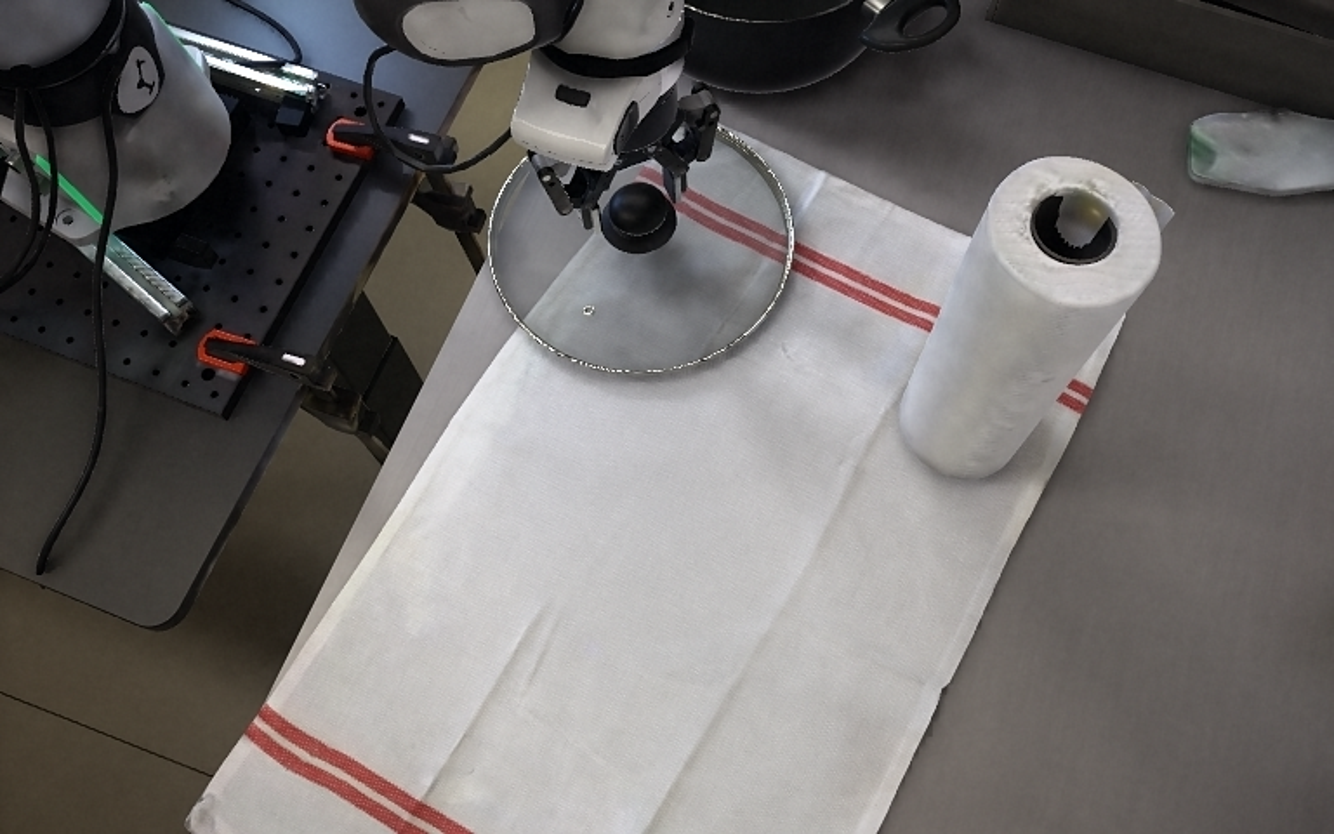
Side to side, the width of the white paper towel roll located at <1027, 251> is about 0.087 m.
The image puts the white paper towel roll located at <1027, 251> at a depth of 0.574 m.
